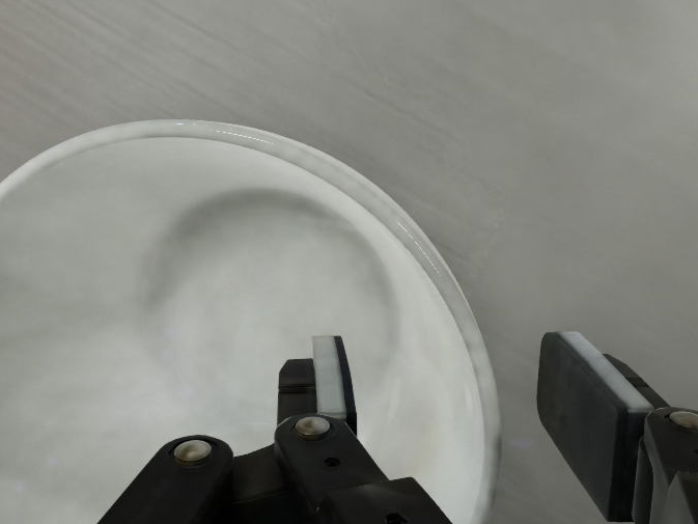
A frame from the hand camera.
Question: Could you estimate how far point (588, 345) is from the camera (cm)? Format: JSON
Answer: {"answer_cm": 15.5}

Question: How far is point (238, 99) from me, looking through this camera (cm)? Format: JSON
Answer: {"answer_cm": 21.5}

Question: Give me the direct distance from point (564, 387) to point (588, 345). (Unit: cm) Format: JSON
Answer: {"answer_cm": 1.0}

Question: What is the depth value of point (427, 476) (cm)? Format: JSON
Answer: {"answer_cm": 18.6}

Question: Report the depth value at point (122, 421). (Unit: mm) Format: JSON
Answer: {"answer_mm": 219}

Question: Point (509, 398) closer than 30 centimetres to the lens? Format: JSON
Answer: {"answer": true}

